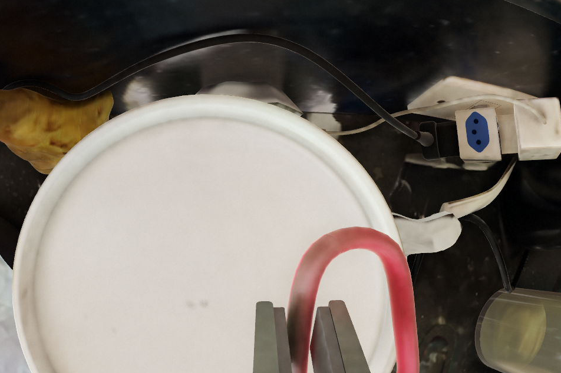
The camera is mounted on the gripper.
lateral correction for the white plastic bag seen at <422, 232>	10.7 centimetres right
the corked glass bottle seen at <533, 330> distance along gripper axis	9.5 centimetres
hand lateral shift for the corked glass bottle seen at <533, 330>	24.6 centimetres right
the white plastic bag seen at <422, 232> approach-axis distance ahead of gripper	12.4 centimetres
